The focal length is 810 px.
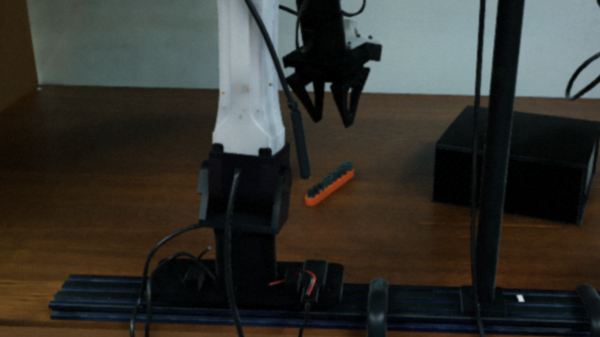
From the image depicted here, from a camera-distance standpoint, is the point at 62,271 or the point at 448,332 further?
the point at 62,271

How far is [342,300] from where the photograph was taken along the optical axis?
851 millimetres

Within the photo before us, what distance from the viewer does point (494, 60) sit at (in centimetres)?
72.1

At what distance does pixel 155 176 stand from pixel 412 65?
0.572 m

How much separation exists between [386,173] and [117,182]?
1.281ft

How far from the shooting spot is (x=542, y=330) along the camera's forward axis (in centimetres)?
81.0

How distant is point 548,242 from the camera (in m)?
0.993

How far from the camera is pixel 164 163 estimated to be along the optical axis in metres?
1.258

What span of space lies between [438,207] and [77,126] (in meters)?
0.665

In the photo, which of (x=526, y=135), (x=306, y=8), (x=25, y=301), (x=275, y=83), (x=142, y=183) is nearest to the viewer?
(x=275, y=83)

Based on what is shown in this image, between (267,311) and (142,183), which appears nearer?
(267,311)

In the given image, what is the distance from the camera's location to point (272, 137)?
79.4cm

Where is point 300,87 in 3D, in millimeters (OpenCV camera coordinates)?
(1, -109, 1085)

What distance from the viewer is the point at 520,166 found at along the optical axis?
3.392 ft

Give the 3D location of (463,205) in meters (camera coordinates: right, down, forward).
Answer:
(0.223, 0.051, 1.091)

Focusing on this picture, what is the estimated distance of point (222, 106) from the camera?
79.4cm

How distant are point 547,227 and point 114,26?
936 mm
